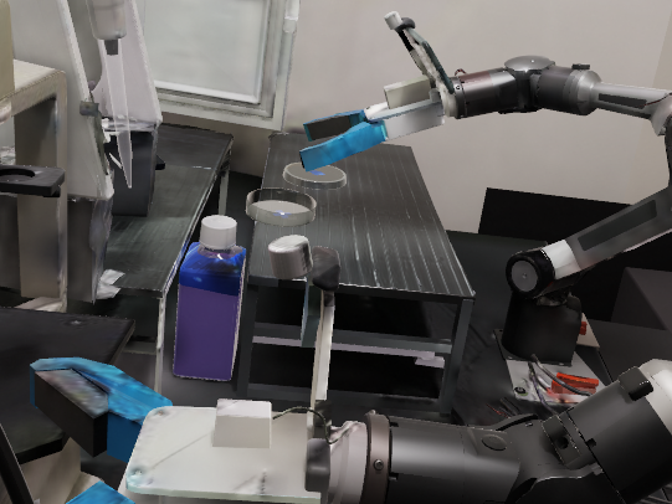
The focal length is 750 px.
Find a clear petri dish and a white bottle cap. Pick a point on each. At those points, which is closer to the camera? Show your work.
Clear petri dish: pixel (278, 210), depth ~ 97.8 cm
White bottle cap: pixel (224, 230), depth ~ 82.5 cm
Compare the depths: 82.5 < 97.8
Answer: white bottle cap
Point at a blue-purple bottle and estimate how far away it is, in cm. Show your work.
Position in the image: (225, 270)
Edge pixels: (201, 378), (214, 249)
Size in the image = sqrt((214 - 201)**2 + (378 - 249)**2) = 130 px
Real size ~ 15.5 cm
Depth = focal length * real size / size in the image = 750 * 15.5 / 130 = 89.4 cm
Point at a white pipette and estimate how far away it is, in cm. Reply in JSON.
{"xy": [112, 15], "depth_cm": 72.9}
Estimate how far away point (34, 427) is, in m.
0.49
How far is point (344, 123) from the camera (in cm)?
102.0
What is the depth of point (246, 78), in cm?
120.5
